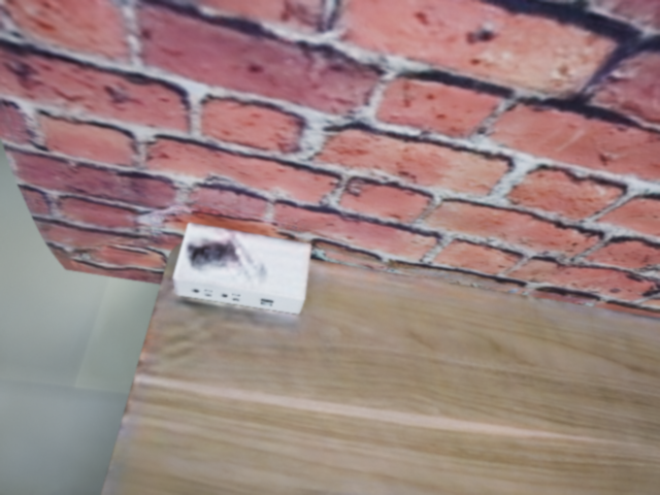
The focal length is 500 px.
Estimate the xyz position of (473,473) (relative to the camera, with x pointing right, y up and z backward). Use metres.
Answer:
(0.152, -0.239, -0.532)

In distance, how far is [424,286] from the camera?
24.69 inches

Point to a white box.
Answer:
(221,251)

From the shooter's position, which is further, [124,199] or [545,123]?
[124,199]

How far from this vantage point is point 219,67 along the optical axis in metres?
0.395

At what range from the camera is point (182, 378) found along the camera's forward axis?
20.43 inches

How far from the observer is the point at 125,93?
42.7cm

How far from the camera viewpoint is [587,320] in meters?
0.651

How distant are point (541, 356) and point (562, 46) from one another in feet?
1.281

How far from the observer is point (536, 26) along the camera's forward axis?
339 millimetres

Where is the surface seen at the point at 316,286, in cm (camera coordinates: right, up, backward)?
(-1.7, -4.6, -59.8)

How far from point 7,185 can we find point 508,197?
5.040 feet

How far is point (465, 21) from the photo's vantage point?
33.9 cm

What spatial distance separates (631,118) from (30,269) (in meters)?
1.487

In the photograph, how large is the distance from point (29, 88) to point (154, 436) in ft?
1.108

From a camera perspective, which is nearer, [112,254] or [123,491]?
[123,491]

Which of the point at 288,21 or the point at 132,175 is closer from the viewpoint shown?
the point at 288,21

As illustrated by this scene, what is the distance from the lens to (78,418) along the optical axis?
4.135ft
